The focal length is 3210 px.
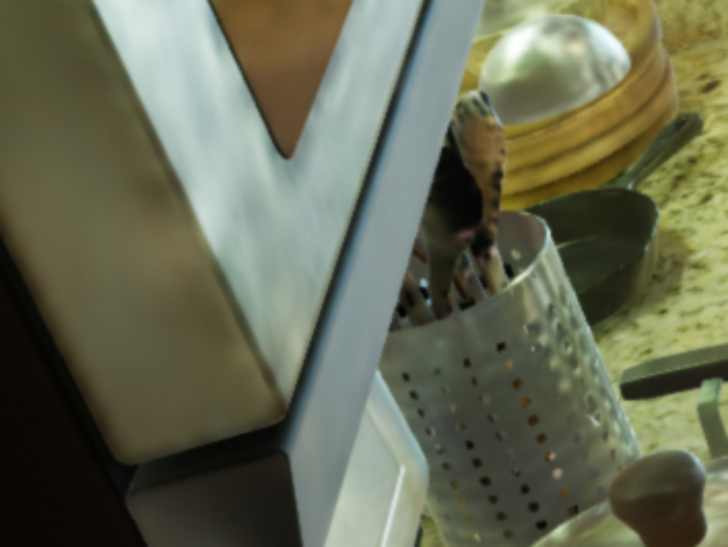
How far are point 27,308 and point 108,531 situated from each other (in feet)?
0.200

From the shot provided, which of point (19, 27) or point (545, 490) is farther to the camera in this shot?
point (545, 490)

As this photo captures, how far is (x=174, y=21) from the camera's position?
76.4 cm

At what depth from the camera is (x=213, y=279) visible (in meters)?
0.744

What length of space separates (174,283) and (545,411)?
956 mm

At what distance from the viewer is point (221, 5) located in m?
0.797

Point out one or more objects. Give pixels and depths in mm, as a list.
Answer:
- wooden plate (524, 180): 2170 mm

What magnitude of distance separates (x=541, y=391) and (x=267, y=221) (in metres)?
0.910

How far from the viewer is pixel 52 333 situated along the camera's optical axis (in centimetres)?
75.8

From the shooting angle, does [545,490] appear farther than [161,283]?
Yes

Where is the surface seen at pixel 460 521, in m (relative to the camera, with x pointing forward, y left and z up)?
(1.725, -0.052, -0.133)

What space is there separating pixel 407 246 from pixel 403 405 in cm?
76.6

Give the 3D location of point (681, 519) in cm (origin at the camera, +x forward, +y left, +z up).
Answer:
(143.4, -14.2, -11.0)

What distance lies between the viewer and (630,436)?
1743 mm

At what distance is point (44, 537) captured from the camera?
0.785 metres

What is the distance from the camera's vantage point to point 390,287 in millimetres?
907

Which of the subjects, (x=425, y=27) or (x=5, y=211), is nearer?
(x=5, y=211)

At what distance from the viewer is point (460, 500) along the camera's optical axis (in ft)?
5.763
